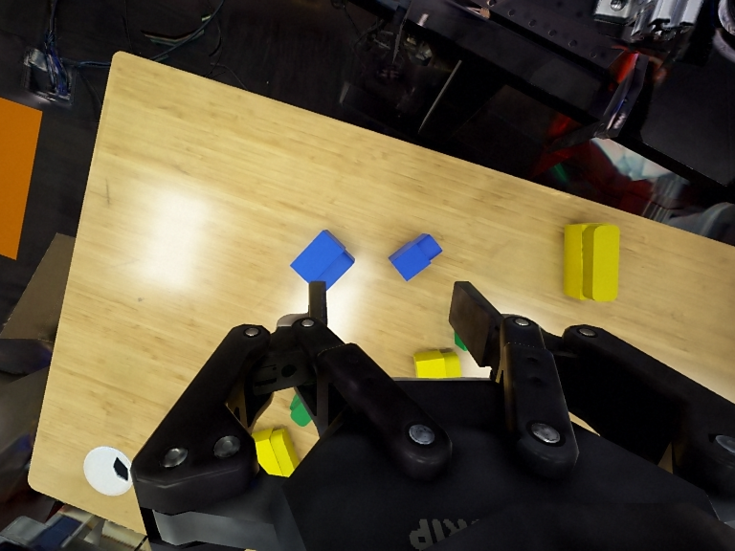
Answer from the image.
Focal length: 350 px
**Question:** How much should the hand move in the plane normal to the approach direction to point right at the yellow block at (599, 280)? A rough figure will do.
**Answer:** 12 inches to the right and 4 inches down

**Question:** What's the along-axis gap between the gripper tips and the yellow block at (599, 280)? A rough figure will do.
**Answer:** approx. 9 inches

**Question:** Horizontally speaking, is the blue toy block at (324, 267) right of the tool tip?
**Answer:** no

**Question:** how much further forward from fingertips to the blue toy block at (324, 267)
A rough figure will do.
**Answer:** approx. 10 inches

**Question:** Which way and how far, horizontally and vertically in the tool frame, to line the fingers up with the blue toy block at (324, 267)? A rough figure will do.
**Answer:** 1 inch to the left and 3 inches down

